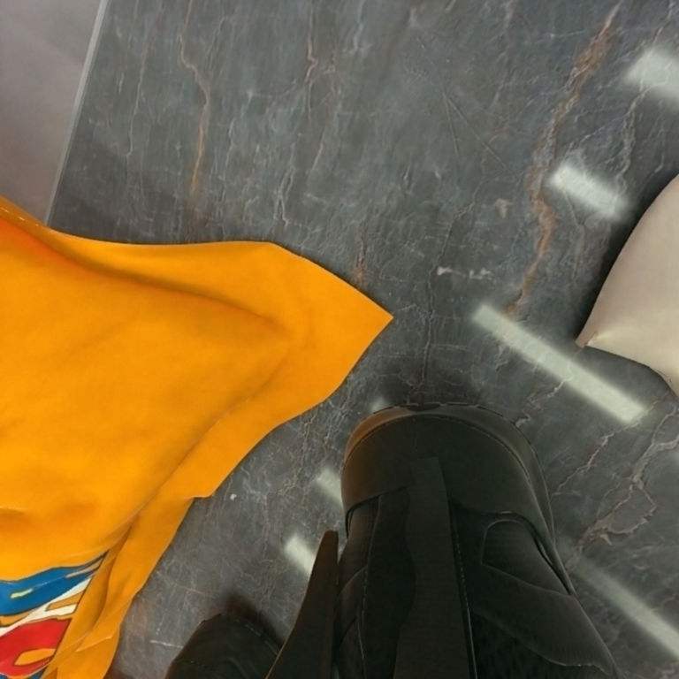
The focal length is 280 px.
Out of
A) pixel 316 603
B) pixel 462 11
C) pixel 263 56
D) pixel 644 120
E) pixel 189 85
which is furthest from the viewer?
pixel 189 85

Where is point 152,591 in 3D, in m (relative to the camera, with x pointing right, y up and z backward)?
(-0.215, -0.290, -0.317)

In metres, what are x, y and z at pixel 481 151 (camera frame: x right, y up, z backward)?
(0.084, 0.112, -0.164)

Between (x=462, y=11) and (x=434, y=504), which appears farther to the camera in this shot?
(x=462, y=11)

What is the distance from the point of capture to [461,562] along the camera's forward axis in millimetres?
68

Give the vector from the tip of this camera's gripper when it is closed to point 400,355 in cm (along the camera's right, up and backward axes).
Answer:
(3.8, 7.5, -8.6)

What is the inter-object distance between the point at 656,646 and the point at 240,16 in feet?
1.63

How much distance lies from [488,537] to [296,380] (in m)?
0.16

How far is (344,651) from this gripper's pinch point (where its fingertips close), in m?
0.04

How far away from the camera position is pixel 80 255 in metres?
0.18

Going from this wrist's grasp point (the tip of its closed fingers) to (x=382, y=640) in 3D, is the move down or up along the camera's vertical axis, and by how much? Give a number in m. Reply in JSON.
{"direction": "up", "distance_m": 0.022}

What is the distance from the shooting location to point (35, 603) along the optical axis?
0.19m

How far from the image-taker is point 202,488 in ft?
0.77

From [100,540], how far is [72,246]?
191 mm

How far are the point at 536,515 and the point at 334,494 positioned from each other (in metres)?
0.16

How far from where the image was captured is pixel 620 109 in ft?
0.46

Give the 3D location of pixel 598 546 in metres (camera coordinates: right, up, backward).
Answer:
(0.156, -0.125, -0.166)

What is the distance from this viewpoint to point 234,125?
21.6cm

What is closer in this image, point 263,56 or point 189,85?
point 263,56

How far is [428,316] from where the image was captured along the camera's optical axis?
184 millimetres

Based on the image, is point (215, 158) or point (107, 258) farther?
point (215, 158)

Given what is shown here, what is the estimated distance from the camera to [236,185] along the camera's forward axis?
221 millimetres

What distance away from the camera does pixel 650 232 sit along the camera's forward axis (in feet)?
0.42

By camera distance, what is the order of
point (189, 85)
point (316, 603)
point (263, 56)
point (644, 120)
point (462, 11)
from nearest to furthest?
point (316, 603) → point (644, 120) → point (462, 11) → point (263, 56) → point (189, 85)

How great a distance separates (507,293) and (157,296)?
214 millimetres

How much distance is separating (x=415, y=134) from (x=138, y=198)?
0.25 meters

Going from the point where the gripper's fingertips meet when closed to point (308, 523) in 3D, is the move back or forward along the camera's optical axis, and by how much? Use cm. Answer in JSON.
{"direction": "forward", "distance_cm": 12.7}
